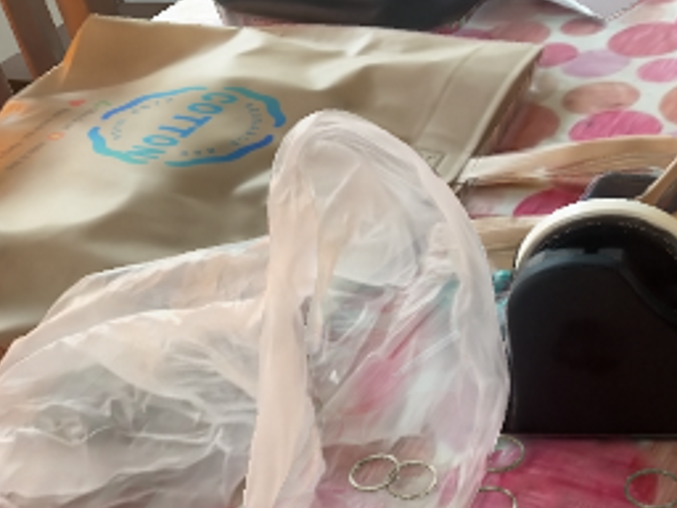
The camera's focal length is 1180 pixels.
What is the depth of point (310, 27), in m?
0.96
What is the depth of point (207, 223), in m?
0.73
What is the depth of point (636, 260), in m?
0.52
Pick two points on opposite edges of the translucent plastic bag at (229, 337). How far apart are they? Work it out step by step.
True size ~ 22.8 cm
Opposite edges: (34, 329), (504, 349)
Size in pixels = sqrt((504 - 34)**2 + (349 - 329)**2) = 470 px
